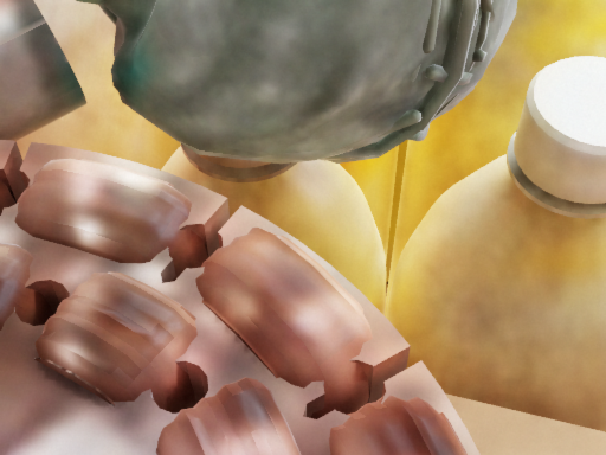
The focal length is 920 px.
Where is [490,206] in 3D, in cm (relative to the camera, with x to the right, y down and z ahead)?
(4.5, -0.5, 22.2)

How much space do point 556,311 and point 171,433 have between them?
0.147 m

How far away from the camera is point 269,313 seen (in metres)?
0.096

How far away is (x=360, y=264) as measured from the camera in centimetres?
24.2

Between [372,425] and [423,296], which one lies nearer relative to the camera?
[372,425]

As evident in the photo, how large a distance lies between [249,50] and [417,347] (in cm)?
13.5

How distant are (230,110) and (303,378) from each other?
0.054 metres

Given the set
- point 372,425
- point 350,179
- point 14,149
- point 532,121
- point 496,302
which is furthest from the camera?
point 350,179

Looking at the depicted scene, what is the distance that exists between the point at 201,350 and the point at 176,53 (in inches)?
1.99

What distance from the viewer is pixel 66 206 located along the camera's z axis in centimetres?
10.5

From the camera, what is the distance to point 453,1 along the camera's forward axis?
146mm

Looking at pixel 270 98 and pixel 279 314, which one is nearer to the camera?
pixel 279 314

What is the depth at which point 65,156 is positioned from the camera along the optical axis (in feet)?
0.369

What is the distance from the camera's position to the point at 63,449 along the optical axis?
3.52 inches

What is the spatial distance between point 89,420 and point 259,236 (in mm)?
27

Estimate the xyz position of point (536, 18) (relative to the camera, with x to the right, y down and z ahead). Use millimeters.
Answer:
(67, -60, 263)

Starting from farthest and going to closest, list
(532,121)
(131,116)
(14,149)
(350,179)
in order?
(131,116) > (350,179) > (532,121) > (14,149)

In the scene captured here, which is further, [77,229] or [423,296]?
[423,296]

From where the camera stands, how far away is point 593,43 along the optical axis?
0.264m

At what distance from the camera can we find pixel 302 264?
0.328 feet

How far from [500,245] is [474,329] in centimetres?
2.3

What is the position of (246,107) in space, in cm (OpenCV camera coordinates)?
(-0.8, -1.7, 13.3)

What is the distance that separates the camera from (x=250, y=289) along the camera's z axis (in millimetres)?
97
